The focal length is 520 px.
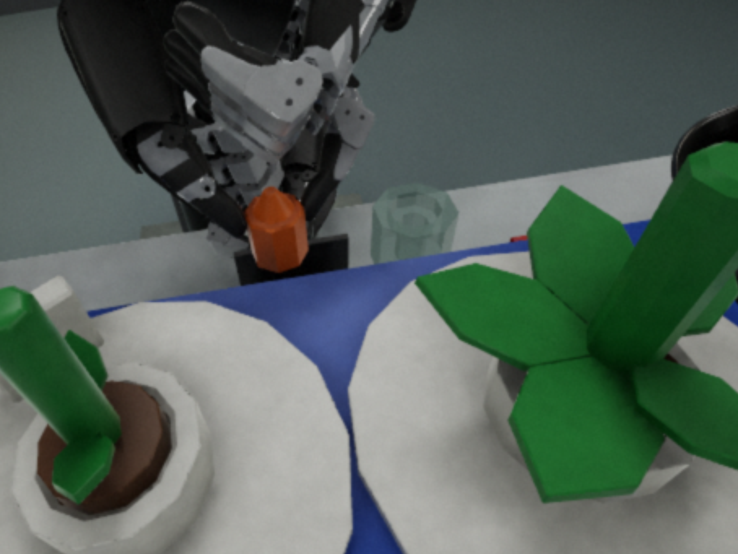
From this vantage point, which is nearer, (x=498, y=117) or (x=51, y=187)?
(x=51, y=187)

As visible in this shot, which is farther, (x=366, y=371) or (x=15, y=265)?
(x=15, y=265)

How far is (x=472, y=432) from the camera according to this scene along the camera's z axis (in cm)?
12.7

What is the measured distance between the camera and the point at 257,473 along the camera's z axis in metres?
0.117

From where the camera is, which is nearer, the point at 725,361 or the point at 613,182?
the point at 725,361

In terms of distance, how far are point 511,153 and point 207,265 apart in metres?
1.481

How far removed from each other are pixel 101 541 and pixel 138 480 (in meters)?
0.012

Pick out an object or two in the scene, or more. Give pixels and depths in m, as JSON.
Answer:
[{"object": "seedling", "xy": [93, 423], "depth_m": 0.089}, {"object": "green plant", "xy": [577, 408], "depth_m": 0.099}, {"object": "orange nozzle", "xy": [285, 244], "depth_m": 0.204}]

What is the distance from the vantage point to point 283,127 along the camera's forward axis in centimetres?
13.9

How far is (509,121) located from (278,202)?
173.2 centimetres

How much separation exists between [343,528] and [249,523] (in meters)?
0.020

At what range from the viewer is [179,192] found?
19.0 centimetres

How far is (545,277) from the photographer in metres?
0.121

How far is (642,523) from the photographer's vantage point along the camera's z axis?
11.7 cm

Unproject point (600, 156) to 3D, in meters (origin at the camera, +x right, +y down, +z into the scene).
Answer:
(0.653, -0.353, 1.667)

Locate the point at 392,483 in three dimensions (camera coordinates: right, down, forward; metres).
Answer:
(0.004, 0.046, 0.118)

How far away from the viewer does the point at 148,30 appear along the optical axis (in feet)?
0.563

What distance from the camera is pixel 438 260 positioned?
169mm
